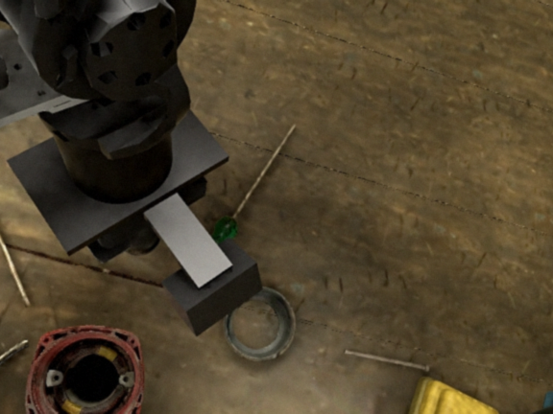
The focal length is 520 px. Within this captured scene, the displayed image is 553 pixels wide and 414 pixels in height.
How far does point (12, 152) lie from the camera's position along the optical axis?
44.3cm

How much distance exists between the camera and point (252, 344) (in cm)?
45.5

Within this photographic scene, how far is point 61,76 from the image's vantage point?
0.548 ft

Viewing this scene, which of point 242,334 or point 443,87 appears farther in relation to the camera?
point 443,87

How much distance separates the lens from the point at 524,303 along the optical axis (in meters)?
0.54

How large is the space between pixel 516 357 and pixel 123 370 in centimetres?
38.0

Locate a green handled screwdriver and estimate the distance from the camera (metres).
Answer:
[222,230], 0.456 metres

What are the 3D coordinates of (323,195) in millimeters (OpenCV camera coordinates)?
(45, -11, 513)

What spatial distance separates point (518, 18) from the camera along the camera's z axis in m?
0.65

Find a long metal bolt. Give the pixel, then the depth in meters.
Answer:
[9, 261], 0.414 meters

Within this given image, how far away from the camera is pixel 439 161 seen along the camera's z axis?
1.840ft

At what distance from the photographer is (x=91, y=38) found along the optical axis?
156mm

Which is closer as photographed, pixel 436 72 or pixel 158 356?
pixel 158 356

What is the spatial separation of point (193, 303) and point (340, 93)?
1.197 feet

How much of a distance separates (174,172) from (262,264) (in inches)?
8.22

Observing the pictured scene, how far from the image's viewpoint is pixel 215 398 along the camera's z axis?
43.4 cm

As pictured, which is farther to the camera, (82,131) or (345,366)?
(345,366)

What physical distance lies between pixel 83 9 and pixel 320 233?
1.228 feet

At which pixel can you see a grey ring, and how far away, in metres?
(270, 353), 0.451 metres

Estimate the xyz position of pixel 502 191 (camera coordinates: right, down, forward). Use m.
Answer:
(0.242, -0.017, 0.572)
